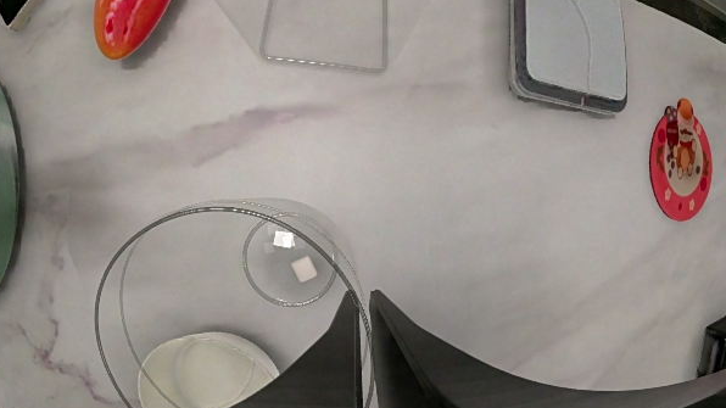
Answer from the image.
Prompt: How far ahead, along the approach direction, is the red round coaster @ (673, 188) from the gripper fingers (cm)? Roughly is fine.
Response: 14 cm

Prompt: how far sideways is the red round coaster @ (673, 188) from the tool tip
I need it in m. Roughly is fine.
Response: right 0.32 m

